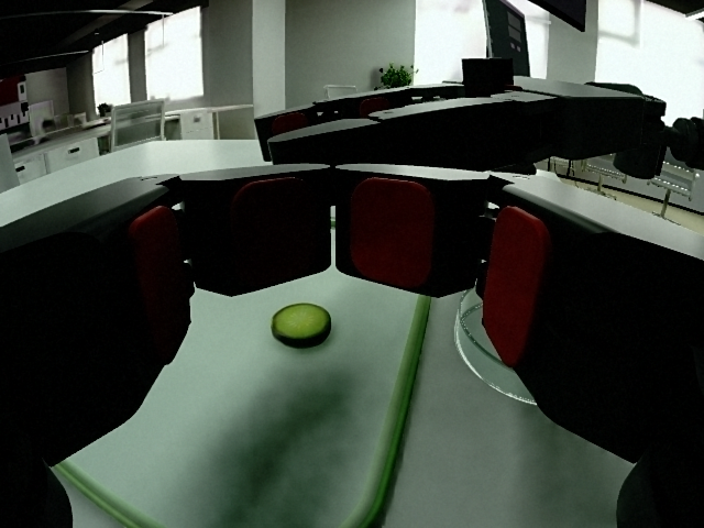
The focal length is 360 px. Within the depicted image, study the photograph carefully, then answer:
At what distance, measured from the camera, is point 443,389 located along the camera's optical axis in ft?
0.53

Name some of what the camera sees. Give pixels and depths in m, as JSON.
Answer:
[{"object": "green cucumber slice", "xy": [301, 327], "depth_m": 0.182}]

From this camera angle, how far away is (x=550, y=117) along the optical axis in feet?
0.66

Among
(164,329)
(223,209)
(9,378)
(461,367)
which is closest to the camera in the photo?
(9,378)

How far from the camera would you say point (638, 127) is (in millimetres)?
212

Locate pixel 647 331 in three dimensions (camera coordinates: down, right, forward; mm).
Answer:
(11, 49, 44)

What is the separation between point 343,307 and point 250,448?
4.10 inches

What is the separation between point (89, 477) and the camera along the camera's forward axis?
9.6 centimetres

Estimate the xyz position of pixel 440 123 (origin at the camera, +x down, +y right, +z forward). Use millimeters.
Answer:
(-73, 46, 172)

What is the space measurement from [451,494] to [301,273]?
0.327ft

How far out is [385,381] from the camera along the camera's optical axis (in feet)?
0.52

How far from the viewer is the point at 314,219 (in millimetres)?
120

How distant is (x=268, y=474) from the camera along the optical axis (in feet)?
0.37

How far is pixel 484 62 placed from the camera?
0.23 meters

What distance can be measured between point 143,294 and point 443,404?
0.14 meters

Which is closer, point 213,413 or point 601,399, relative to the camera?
point 601,399

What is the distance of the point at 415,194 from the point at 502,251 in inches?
1.32

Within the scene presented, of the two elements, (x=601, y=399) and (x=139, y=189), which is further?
(x=139, y=189)
